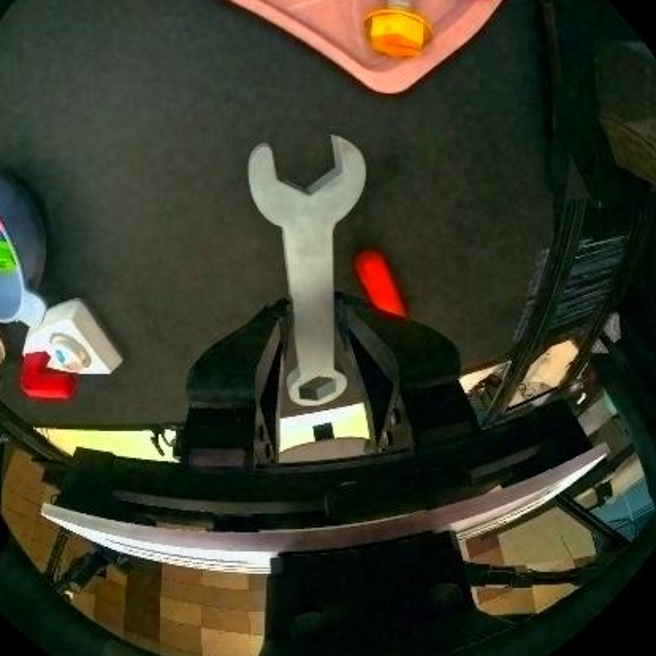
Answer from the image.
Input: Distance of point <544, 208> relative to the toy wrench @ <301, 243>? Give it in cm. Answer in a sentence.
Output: The actual distance between the toy wrench @ <301, 243> and point <544, 208> is close to 21.7 cm.
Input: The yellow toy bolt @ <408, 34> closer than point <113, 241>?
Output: Yep
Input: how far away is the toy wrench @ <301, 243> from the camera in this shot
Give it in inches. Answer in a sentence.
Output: The depth of the toy wrench @ <301, 243> is 4.5 in.
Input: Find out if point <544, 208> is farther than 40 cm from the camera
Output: Nope
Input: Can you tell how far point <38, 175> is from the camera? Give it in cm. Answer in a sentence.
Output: The distance from the camera to point <38, 175> is 11.3 cm.
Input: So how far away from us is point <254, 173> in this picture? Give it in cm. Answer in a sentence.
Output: The distance between the lens and point <254, 173> is 9.0 cm.
